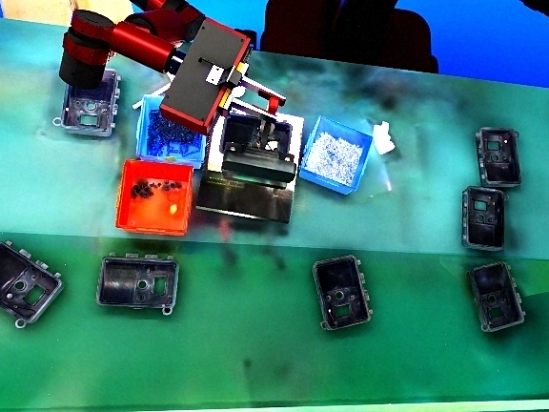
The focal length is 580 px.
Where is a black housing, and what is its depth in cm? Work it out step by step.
Position in the image: (484, 280)
Edge pixels: (487, 264), (505, 327)
Size in the image = √((505 − 487)² + (327 − 264)²) = 66 px
Actual size ≈ 13.9 cm
Distance from the camera = focal length × actual size ÷ size in the image = 580 × 13.9 ÷ 66 = 122.2 cm
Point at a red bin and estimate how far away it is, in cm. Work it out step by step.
Position in the image: (168, 206)
Edge pixels: (118, 194), (191, 201)
Size in the image = √((191 − 118)² + (201 − 194)²) = 73 px
Actual size ≈ 13.2 cm
Distance from the camera = focal length × actual size ÷ size in the image = 580 × 13.2 ÷ 73 = 104.9 cm
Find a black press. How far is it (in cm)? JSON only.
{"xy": [260, 179], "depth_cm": 109.4}
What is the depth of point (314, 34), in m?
1.786
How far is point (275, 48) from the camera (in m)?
1.743
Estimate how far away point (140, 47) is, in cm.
83.8
